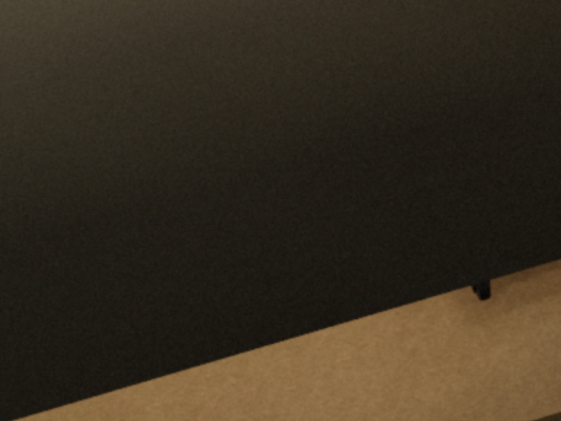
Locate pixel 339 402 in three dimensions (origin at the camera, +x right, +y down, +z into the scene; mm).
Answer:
(107, 344, 4905)

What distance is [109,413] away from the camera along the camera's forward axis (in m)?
4.935

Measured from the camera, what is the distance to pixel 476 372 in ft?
16.147

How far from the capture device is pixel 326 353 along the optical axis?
4.977 metres

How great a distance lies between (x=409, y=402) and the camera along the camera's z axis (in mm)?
4892

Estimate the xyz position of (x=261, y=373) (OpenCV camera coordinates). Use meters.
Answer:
(-0.034, 0.295, 4.961)

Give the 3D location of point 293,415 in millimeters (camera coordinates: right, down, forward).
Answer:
(23, 367, 4896)

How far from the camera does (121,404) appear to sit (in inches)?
194.67

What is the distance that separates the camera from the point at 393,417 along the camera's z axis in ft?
15.995

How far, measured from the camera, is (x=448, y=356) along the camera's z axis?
4949 mm

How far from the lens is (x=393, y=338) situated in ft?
16.353

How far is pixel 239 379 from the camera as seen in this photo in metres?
4.957
